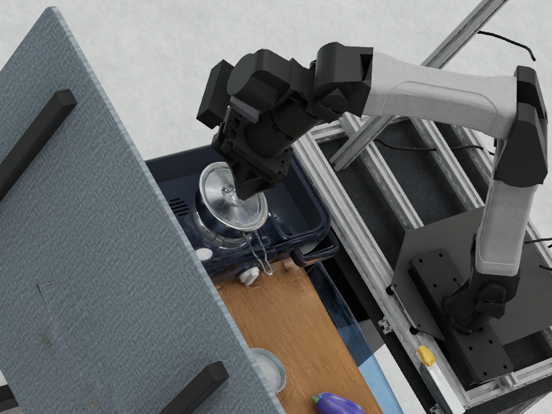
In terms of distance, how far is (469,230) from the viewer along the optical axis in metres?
3.181

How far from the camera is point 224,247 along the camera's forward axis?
114.04 inches

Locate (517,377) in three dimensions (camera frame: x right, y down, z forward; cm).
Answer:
(34.0, 24.0, 314.3)

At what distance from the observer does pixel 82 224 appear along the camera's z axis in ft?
8.616

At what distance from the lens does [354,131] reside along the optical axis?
126.20 inches

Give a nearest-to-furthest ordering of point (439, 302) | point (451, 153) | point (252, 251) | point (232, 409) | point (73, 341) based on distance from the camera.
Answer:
1. point (232, 409)
2. point (73, 341)
3. point (252, 251)
4. point (439, 302)
5. point (451, 153)

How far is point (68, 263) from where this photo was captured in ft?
8.737

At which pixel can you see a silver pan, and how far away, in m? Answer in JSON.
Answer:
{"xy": [238, 234], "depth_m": 2.879}

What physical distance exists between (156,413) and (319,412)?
35.0 centimetres

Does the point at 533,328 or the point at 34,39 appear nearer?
the point at 34,39

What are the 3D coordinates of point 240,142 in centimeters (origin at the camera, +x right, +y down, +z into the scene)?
(-4.4, -8.0, 277.5)

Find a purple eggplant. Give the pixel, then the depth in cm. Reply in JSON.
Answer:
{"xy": [336, 407], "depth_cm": 286.2}

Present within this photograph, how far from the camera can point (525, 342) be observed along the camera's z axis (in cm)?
320.9

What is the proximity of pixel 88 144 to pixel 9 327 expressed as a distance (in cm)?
31.8

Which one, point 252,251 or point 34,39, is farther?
point 252,251

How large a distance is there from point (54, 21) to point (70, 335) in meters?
0.383

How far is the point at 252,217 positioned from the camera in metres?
2.895

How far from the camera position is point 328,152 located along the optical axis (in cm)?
321.1

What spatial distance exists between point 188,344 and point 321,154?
0.678 m
